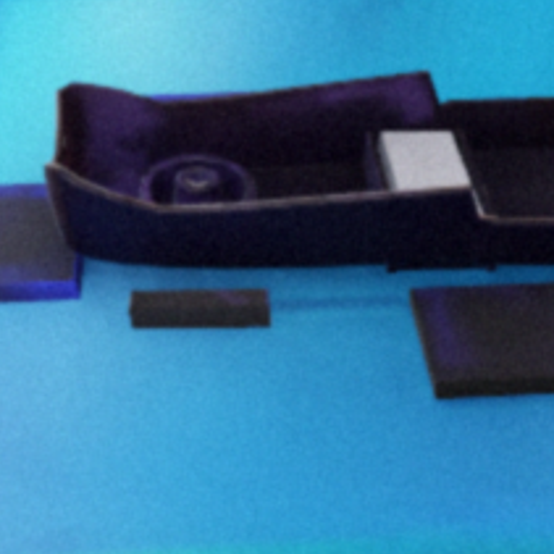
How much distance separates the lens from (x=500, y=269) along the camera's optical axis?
137 millimetres

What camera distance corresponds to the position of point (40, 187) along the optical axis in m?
0.14

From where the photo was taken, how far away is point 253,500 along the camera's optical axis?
4.25 inches

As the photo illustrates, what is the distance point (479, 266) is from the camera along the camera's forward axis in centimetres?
13.3

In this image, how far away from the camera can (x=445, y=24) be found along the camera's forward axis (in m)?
0.18

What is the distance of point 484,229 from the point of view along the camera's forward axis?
0.13m

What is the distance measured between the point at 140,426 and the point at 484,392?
3.9 centimetres

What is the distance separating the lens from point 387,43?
0.18 m

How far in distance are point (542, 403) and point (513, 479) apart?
0.01m

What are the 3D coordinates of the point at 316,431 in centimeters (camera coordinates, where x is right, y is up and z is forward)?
(0.4, -1.7, 11.5)

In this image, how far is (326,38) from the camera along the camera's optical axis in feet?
0.59

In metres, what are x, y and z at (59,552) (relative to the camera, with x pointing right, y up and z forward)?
(-0.021, -0.026, 0.103)

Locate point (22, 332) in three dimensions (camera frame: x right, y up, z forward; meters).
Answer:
(-0.031, -0.007, 0.126)

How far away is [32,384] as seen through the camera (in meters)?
0.12
